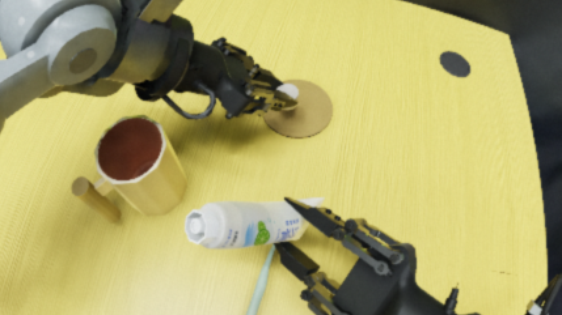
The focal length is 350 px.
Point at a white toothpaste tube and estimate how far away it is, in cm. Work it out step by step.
Position in the image: (246, 229)
Opposite edges: (246, 201), (246, 246)
Size in the image = 246 - 201 = 45 px
Physical size: about 3.4 cm
Distance = focal length * physical size / size in the image = 350 * 3.4 / 45 = 26.4 cm
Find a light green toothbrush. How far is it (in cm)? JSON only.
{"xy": [261, 284], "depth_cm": 36.9}
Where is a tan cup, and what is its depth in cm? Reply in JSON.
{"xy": [132, 141], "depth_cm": 37.8}
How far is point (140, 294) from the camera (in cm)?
35.9
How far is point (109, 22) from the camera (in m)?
0.193
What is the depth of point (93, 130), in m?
0.447
